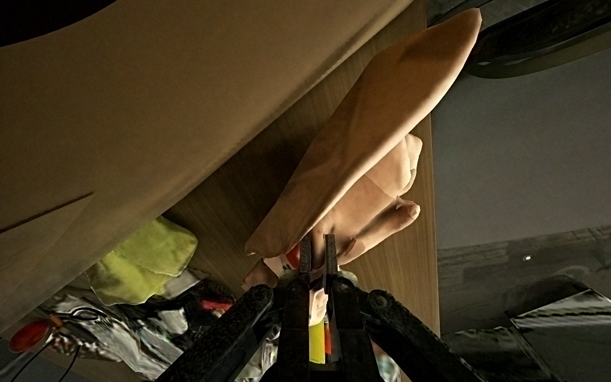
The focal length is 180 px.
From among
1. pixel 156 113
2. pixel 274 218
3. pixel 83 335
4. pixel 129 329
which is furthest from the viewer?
pixel 83 335

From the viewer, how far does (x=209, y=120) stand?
0.128 feet

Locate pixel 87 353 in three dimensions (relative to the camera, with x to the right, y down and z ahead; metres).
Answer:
(-0.621, 0.461, 0.505)

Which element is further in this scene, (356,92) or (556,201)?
(556,201)

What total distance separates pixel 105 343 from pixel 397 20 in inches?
34.14

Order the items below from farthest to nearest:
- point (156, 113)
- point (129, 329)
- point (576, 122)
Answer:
point (129, 329), point (576, 122), point (156, 113)

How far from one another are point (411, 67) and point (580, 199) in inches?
24.97

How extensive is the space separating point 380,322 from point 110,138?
11.1 cm

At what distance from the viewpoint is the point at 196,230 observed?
282 millimetres

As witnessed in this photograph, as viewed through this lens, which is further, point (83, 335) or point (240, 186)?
point (83, 335)

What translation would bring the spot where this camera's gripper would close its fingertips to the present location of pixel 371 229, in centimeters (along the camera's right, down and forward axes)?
(4.5, -0.8, 0.6)

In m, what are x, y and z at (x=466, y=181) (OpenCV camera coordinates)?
(0.338, -0.021, 0.372)

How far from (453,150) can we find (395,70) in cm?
35.4

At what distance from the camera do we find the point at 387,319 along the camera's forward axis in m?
0.080

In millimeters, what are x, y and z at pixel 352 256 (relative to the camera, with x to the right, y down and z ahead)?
(38, 53, 143)

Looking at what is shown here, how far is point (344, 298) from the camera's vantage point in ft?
0.288

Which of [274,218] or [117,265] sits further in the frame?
[117,265]

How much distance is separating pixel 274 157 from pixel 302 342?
184 millimetres

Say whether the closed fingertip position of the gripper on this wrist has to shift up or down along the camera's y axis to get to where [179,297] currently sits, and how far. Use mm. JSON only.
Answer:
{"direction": "down", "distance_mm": 172}

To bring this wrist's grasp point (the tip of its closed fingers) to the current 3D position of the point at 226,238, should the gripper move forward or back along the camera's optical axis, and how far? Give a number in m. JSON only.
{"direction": "forward", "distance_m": 0.149}

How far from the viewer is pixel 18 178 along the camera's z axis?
0.052 feet

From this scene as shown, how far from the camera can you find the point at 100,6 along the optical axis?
0.162 metres

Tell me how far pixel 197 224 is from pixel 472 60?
0.415m

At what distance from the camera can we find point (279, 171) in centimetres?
22.7

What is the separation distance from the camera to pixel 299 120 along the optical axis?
0.197 metres

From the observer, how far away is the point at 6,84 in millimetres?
10

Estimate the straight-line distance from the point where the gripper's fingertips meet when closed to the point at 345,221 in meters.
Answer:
0.028
